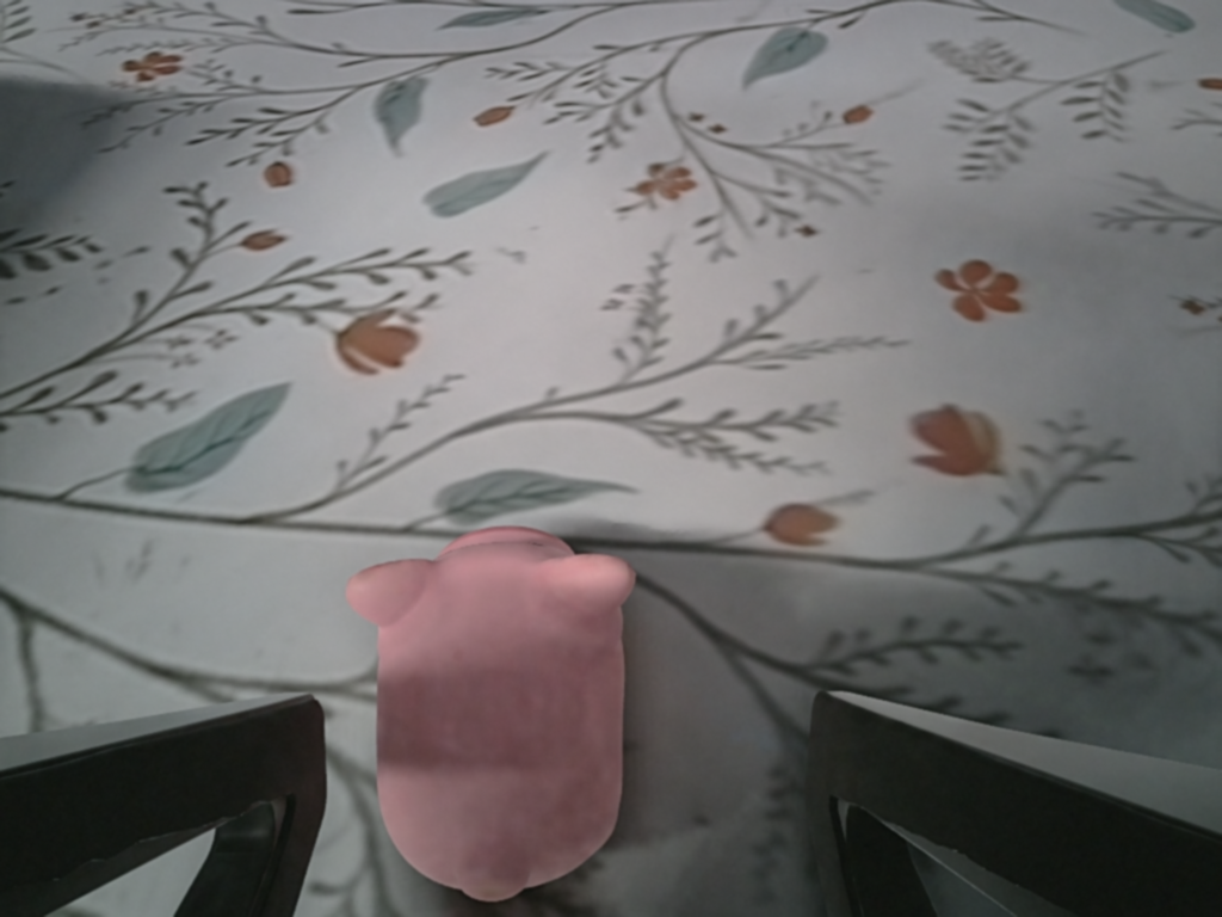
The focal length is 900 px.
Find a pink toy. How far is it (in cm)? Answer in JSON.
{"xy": [507, 656], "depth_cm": 10.2}
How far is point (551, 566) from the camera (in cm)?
10.7
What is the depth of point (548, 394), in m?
0.163
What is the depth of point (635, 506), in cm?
14.7
